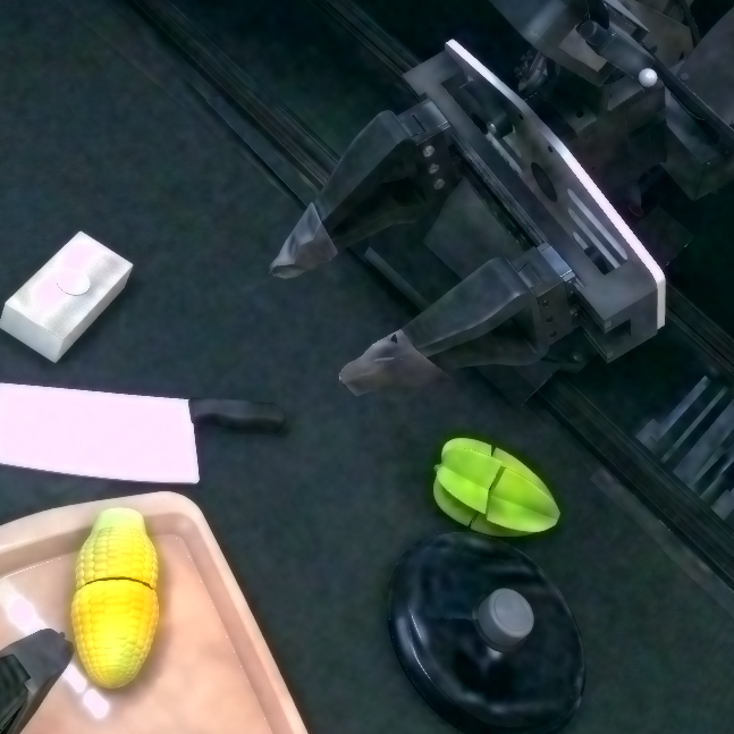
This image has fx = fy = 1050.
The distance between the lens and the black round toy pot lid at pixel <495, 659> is 0.543 m.
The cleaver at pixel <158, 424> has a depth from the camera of 0.549 m.
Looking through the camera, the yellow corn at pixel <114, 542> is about 0.464 m away.
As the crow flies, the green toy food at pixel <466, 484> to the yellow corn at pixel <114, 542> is 0.203 m.
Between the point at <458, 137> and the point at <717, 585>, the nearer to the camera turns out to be the point at <458, 137>.
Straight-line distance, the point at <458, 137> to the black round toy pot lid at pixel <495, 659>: 0.267 m.
